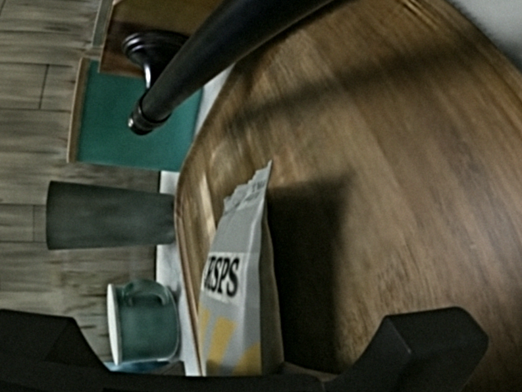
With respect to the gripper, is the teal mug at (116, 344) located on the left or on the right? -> left
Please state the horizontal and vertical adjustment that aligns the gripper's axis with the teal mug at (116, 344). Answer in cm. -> left by 14.4, down by 15.0
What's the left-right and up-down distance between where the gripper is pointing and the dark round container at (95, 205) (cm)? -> left by 15.5, up by 0.5
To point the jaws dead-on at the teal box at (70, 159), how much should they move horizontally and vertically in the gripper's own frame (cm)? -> left by 17.3, up by 6.4
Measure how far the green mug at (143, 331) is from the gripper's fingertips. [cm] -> 25.1
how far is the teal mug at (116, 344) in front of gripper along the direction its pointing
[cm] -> 15.8
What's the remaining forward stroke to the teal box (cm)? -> 21.4
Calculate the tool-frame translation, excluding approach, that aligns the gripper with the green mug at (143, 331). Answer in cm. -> left by 11.0, down by 14.2
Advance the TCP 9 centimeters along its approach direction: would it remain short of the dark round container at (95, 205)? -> yes
